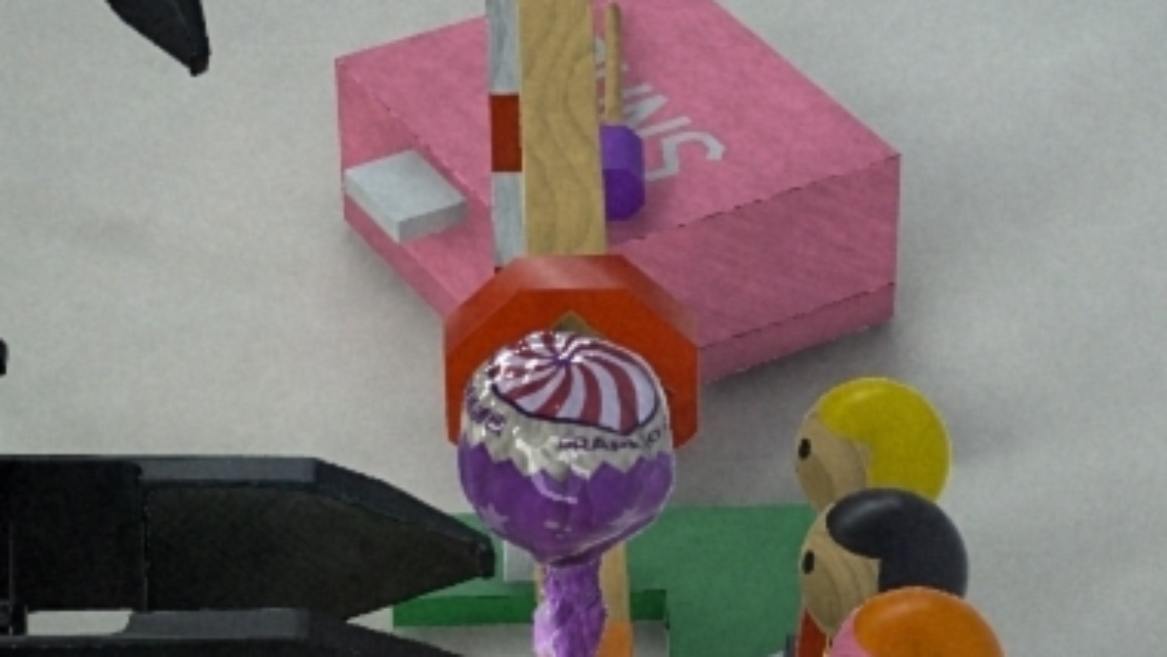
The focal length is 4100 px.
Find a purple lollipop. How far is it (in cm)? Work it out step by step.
Position in the image: (572, 437)
Edges: (479, 518), (657, 518)
Size in pixels = 657 − 479 = 178 px
Real size ≈ 2.1 cm
Depth = focal length × real size / size in pixels = 4100 × 2.1 / 178 = 48.4 cm
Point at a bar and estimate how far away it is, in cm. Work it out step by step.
Position in the image: (548, 29)
Edges: (519, 96), (598, 91)
Size in pixels = √((598 − 519)² + (96 − 91)²) = 79 px
Real size ≈ 1.2 cm
Depth = focal length × real size / size in pixels = 4100 × 1.2 / 79 = 62.3 cm
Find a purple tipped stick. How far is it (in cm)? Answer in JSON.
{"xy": [631, 151], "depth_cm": 91.4}
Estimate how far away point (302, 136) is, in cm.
102.7
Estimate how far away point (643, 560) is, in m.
0.881
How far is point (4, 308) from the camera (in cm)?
96.5
